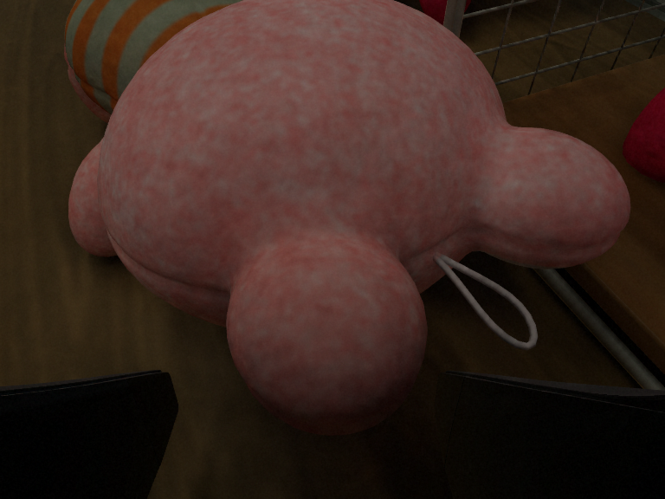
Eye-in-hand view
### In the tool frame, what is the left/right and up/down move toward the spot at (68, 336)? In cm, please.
7.5 cm left; 2.5 cm down.

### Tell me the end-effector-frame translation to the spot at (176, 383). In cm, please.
3.8 cm left; 2.9 cm down; 2.4 cm forward.

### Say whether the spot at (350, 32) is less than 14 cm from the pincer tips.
Yes.

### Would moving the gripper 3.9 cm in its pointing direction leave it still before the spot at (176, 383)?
No.

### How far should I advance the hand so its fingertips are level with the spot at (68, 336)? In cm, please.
3.9 cm.

